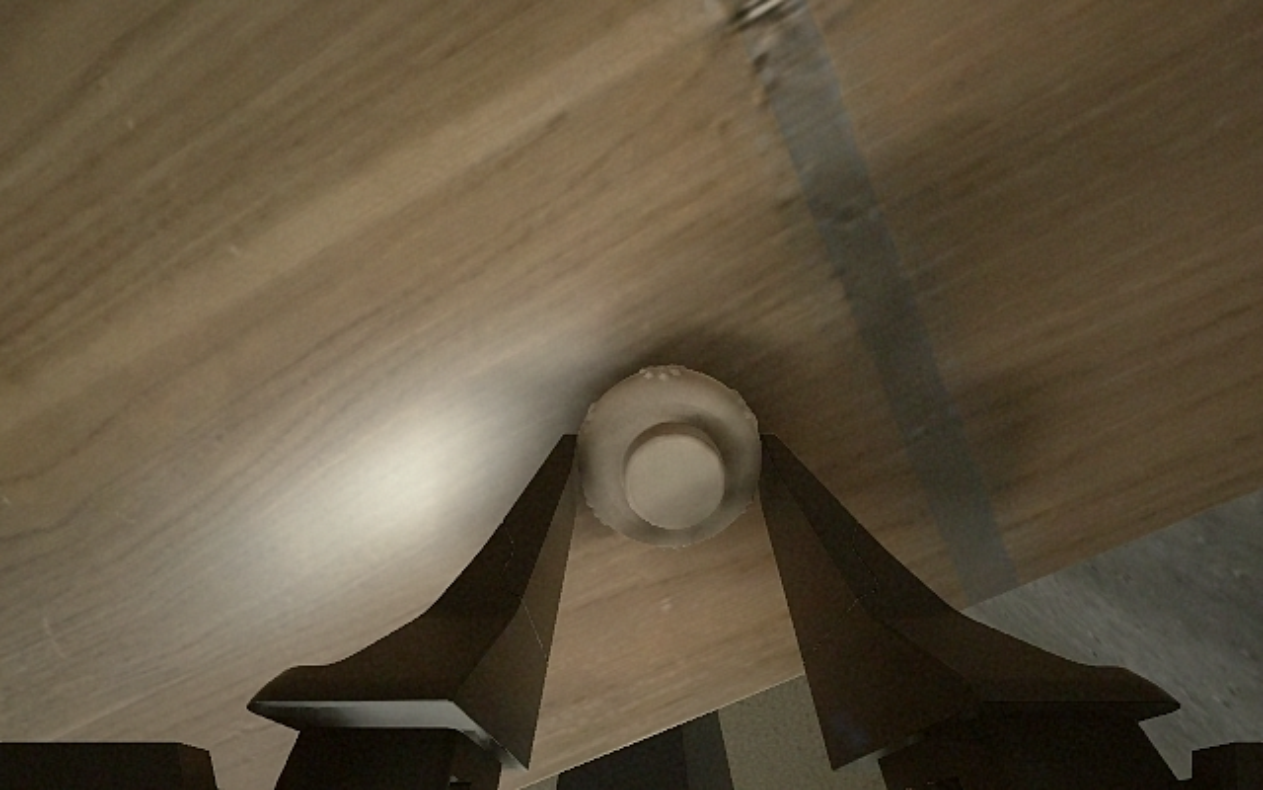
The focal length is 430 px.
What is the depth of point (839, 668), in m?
0.087
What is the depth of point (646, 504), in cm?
10.6
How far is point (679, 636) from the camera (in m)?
0.162
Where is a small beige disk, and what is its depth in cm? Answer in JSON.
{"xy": [695, 441], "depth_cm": 10.3}
